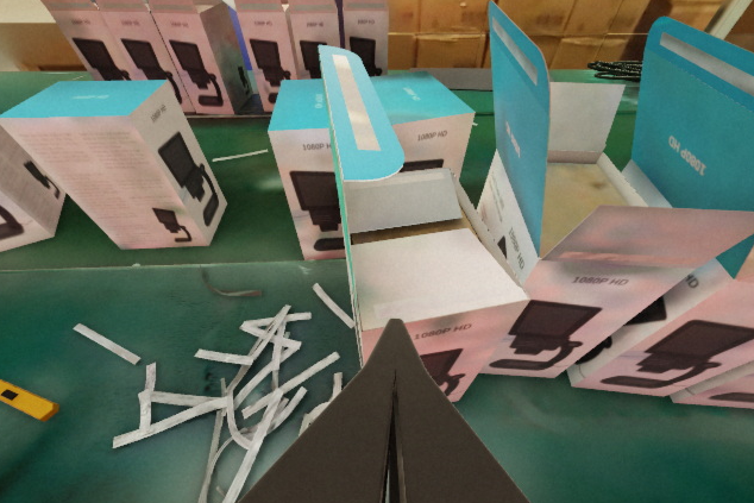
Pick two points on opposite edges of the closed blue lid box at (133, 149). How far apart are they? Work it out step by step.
Actual size: about 20.3 cm
Edges: (78, 204), (180, 105)
Apparent size = sqrt((180 - 78)^2 + (204 - 105)^2) = 142 px
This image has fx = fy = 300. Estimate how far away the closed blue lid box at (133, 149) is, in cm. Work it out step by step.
Distance from the camera = focal length * actual size / apparent size = 300 * 20.3 / 142 = 42.9 cm
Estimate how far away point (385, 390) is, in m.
0.063
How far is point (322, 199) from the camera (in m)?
0.408
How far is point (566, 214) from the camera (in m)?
0.257
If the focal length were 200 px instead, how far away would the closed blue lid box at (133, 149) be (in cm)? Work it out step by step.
Distance from the camera = focal length * actual size / apparent size = 200 * 20.3 / 142 = 28.6 cm
